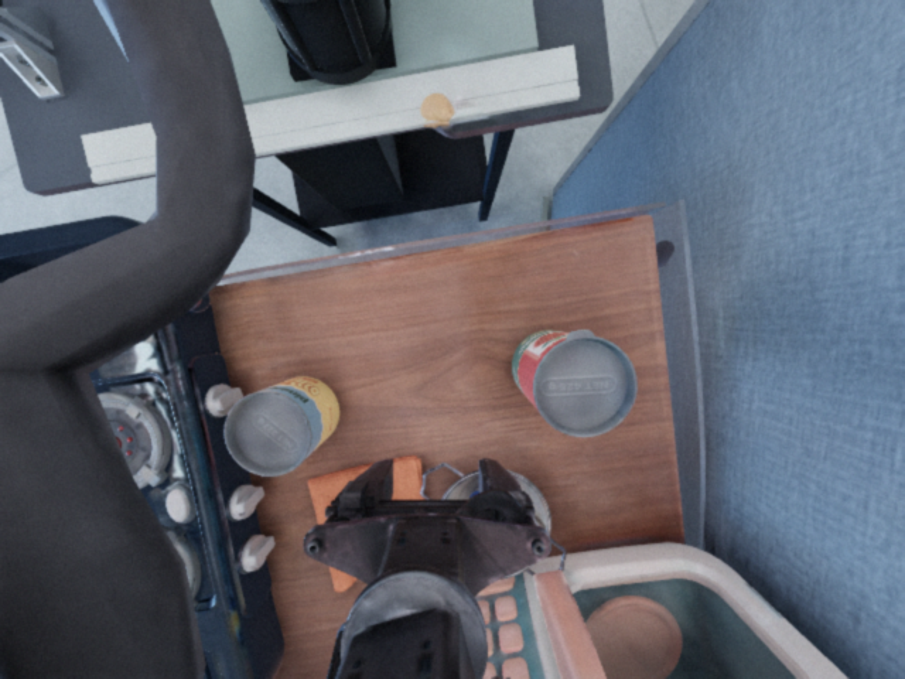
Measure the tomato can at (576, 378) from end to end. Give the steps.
Real span ≈ 9.0 cm
Endpoints: (532, 334), (620, 422)
Span in the image = √((620 − 532)² + (422 − 334)²) = 124 px
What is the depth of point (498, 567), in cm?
12.6
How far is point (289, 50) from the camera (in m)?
0.239
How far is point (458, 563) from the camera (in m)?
0.100
